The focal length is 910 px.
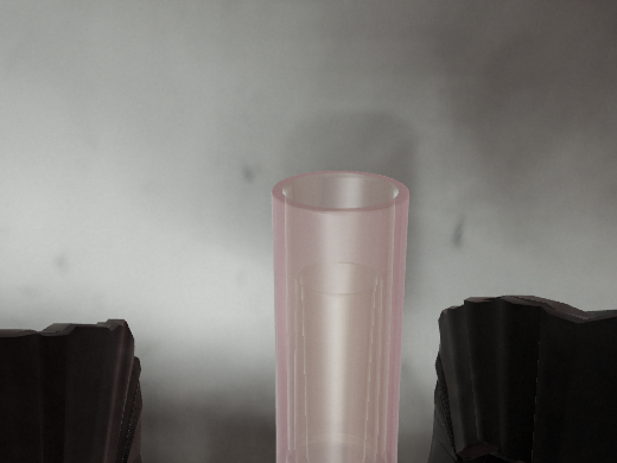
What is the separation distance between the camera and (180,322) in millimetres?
115

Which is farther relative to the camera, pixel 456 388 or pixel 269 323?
pixel 269 323

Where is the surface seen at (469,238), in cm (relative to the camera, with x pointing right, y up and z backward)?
(2.0, -0.1, -11.2)

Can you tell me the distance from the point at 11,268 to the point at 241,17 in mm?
42

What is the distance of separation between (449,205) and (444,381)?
33mm

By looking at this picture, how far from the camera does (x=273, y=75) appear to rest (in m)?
0.104

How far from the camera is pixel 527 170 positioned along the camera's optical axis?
4.28 inches

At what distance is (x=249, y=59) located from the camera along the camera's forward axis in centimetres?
10.4

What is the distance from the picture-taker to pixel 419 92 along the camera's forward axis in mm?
105

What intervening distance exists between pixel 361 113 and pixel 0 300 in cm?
5.1

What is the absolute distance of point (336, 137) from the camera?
0.107 metres

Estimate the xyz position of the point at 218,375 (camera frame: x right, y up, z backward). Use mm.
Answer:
(-12, -19, -118)

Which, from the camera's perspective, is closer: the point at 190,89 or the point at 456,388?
the point at 456,388

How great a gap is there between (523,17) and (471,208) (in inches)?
0.91

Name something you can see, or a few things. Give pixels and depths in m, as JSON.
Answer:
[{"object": "translucent pen cap", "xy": [347, 348], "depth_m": 0.099}]

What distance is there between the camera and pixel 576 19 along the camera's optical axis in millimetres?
103

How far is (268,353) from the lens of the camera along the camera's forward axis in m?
0.117
